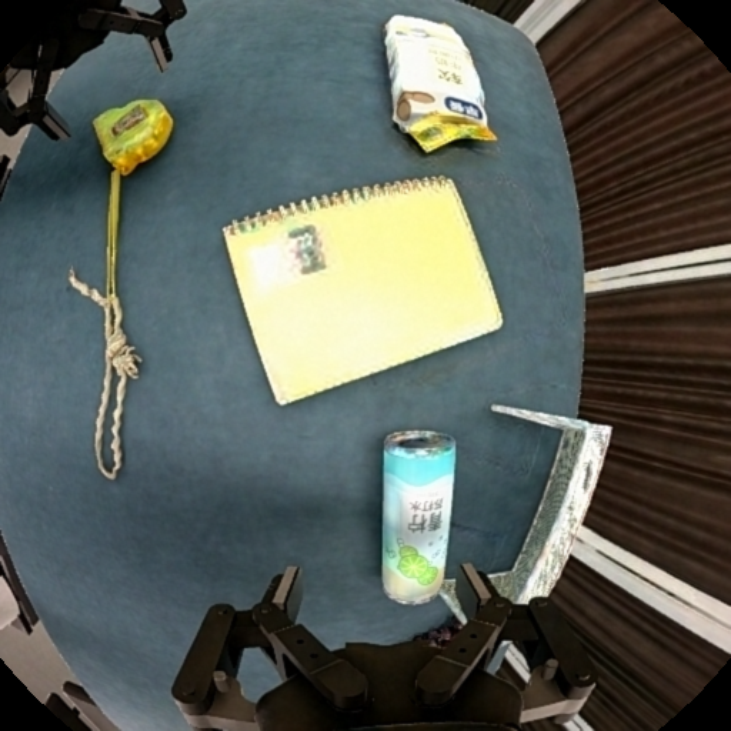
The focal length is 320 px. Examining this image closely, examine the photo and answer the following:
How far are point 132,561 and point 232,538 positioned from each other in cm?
12.2

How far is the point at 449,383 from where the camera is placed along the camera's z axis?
274 mm

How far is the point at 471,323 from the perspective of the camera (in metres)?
0.265

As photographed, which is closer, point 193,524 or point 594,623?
point 193,524

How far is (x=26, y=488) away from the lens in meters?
0.187

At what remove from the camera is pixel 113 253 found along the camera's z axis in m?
0.203

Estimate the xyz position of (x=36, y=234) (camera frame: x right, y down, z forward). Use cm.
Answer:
(-33.2, -13.2, 18.3)

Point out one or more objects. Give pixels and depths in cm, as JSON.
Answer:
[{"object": "yellow spiral notebook", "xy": [423, 263], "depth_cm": 25.4}, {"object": "mesh container", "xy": [577, 484], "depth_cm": 18.0}, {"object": "tape measure", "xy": [126, 134], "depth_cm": 17.1}]

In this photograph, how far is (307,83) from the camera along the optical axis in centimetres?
23.4

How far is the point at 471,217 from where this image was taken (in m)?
0.274

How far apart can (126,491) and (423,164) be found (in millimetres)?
408

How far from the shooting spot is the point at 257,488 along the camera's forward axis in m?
0.244

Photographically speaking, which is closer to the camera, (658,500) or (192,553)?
(192,553)

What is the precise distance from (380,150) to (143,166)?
8.81 inches

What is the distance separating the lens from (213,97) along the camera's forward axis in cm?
21.5

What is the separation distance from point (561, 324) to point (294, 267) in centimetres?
27.5

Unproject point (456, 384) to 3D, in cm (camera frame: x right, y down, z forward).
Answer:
(8.0, 1.7, 27.6)

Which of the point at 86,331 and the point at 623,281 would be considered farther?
the point at 623,281
